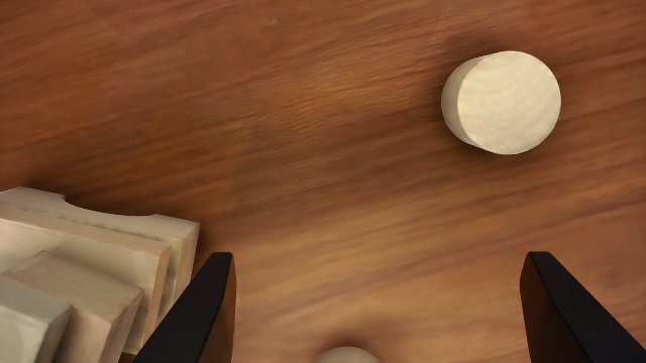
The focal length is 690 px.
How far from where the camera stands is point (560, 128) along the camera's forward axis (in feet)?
0.738

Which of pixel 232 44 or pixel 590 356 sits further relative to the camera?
pixel 232 44

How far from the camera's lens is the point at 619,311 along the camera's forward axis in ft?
0.762

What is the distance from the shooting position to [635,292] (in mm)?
231

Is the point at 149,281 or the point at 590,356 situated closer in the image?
the point at 590,356

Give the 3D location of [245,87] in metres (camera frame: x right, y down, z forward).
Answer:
(-0.025, -0.031, 0.224)

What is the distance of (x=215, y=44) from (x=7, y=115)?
0.236 ft

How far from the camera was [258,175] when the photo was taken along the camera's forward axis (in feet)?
0.747

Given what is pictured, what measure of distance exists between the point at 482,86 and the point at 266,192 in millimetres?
78

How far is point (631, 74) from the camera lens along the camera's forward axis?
0.731 ft

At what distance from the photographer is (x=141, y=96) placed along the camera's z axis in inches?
8.85

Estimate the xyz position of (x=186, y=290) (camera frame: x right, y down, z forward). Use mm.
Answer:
(-24, 20, 124)

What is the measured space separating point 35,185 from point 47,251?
51mm

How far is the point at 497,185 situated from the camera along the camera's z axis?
22.7cm

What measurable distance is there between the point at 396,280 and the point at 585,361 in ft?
0.401

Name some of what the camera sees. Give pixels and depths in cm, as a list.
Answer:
- wooden arch block (176, 228): 21.4 cm

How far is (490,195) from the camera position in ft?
0.747

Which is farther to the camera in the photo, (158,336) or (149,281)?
(149,281)
